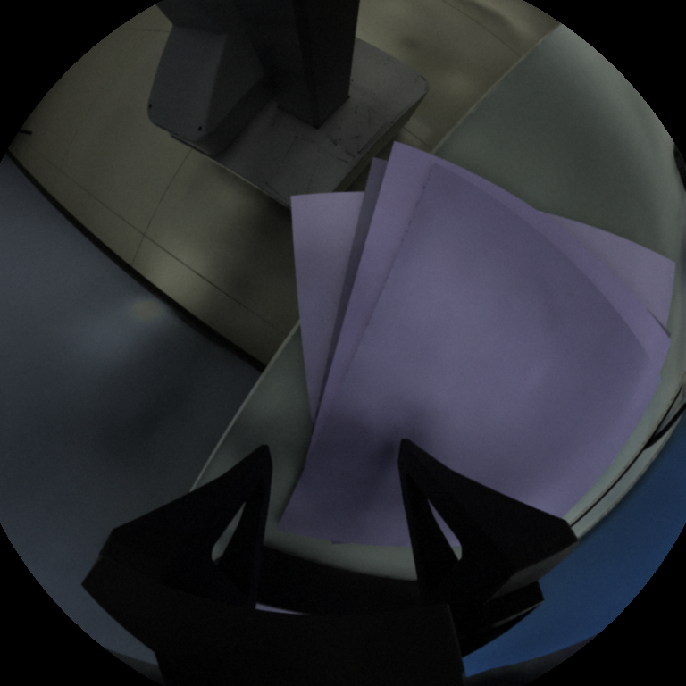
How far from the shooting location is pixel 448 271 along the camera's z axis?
0.088m

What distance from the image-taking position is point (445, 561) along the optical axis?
6.6cm

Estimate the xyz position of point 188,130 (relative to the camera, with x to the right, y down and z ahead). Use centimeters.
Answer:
(-31.2, -42.7, 35.2)

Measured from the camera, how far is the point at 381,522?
14.0 cm

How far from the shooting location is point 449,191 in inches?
3.08

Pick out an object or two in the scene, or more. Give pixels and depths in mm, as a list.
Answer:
- white paper sheet (451, 368): 102 mm

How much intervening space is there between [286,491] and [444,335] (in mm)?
119

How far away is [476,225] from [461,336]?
0.141 feet

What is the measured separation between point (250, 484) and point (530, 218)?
0.480ft

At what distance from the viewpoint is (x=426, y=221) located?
0.269 ft

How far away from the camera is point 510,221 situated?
0.268ft

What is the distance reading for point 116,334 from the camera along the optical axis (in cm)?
52.6

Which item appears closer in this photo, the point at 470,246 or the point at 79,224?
the point at 470,246

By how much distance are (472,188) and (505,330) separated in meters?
0.058

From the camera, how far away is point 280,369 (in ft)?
0.350

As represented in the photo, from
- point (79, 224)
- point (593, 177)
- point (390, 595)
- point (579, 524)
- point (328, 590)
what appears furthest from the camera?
point (79, 224)

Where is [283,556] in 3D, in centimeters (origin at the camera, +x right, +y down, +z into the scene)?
(-4.6, 16.6, 15.8)
